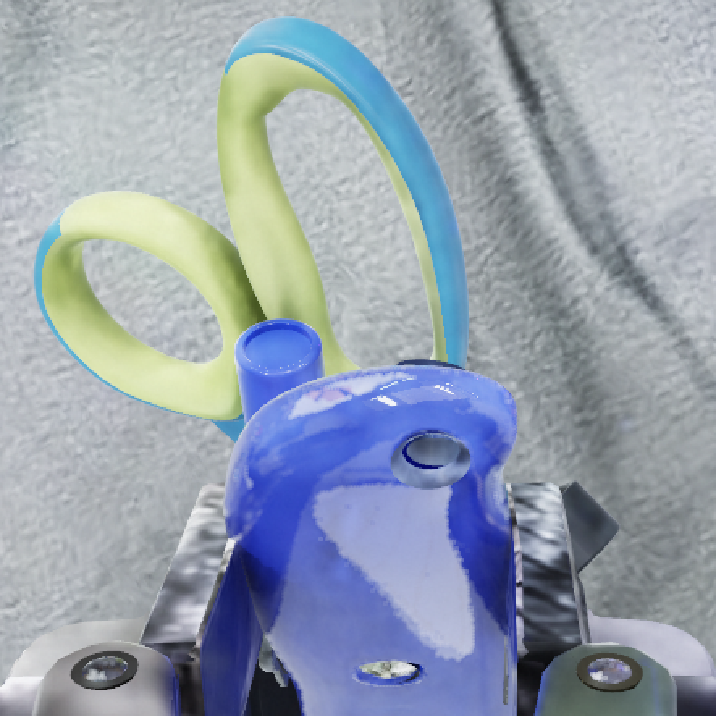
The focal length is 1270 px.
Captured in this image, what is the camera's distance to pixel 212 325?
1.242ft

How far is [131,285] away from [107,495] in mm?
62

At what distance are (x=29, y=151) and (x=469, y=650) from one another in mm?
270

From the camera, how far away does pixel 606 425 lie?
366 millimetres

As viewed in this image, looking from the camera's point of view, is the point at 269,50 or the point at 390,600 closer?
the point at 390,600

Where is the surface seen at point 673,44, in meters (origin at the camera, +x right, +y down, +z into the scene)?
(0.093, -0.093, 0.374)

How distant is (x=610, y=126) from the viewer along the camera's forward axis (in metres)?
0.36

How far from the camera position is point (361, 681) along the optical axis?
0.544 feet

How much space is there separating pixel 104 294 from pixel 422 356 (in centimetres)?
9.5

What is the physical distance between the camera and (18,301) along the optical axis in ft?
1.24

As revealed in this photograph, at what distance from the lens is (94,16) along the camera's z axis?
15.47 inches

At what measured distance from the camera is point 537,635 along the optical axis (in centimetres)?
11.9

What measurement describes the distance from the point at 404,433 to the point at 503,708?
0.08 meters

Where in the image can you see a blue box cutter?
[424, 524]

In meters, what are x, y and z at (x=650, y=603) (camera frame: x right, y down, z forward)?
(0.084, 0.070, 0.355)

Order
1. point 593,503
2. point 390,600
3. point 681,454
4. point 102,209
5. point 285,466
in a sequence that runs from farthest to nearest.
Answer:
point 681,454 → point 593,503 → point 102,209 → point 390,600 → point 285,466

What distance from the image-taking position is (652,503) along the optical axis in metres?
0.36

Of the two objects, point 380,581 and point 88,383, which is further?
point 88,383
